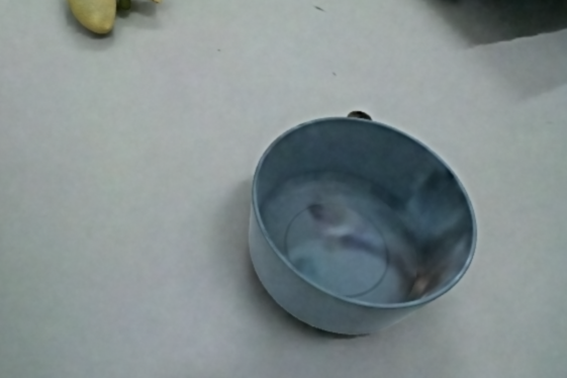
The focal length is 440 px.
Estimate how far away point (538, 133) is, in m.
0.344
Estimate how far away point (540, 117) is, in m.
0.354
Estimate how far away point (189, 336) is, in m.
0.231
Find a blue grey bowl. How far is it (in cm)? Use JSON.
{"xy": [408, 220], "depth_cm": 27.5}
